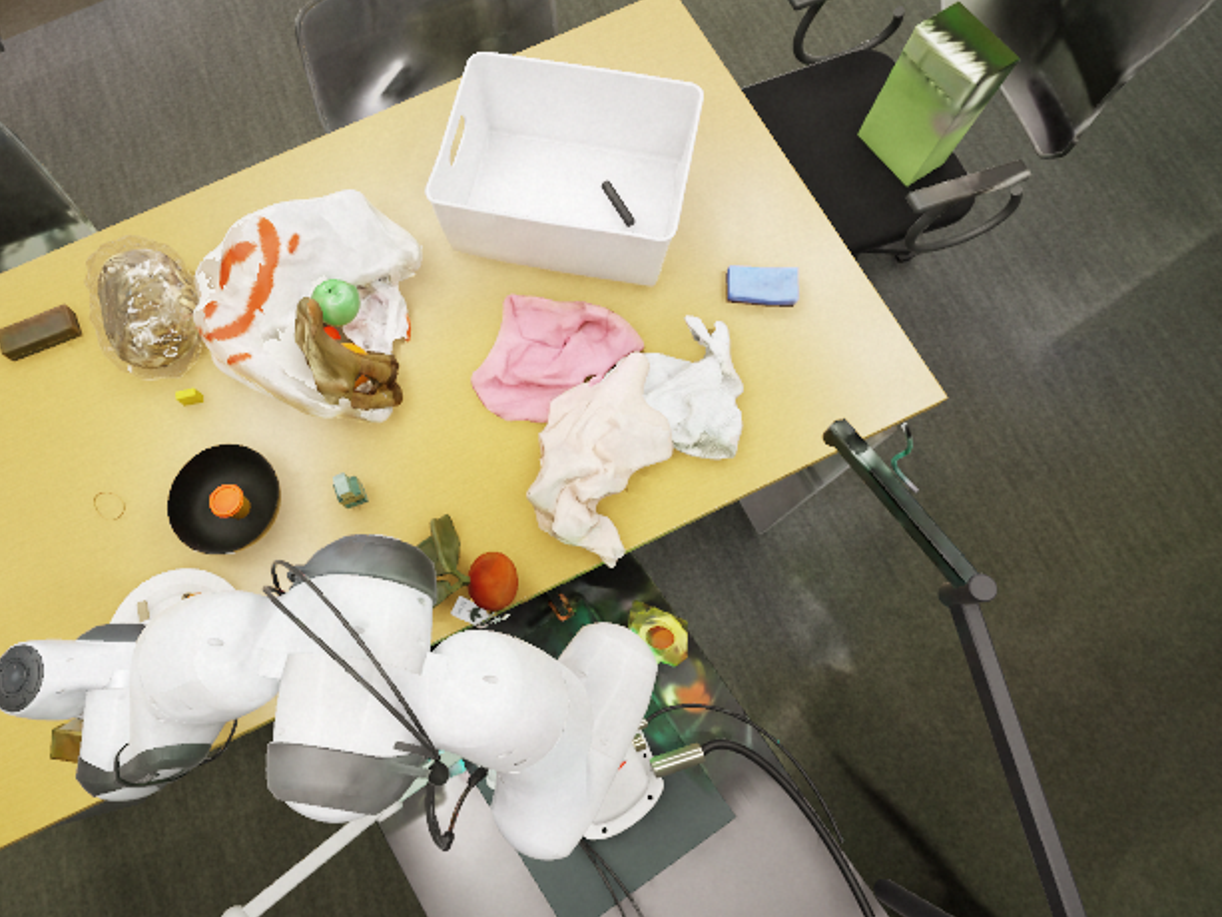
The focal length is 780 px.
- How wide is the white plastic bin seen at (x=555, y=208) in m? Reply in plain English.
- 0.40 m
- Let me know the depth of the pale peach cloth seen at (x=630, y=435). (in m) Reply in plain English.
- Estimated at 1.16 m.
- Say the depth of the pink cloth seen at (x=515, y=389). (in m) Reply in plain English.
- Looks like 1.26 m.
